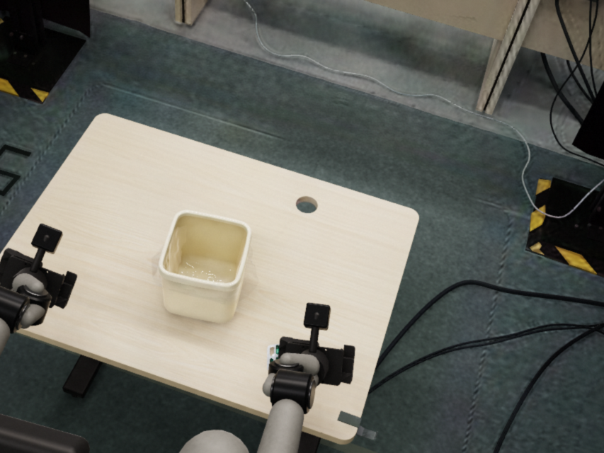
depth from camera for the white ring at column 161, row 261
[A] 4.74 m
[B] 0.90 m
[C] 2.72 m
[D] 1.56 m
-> D
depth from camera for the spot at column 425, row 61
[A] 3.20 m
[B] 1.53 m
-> A
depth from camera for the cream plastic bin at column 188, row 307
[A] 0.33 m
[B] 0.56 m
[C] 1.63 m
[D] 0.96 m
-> C
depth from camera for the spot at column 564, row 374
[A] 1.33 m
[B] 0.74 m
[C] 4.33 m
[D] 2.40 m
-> D
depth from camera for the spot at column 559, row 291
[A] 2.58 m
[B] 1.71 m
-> A
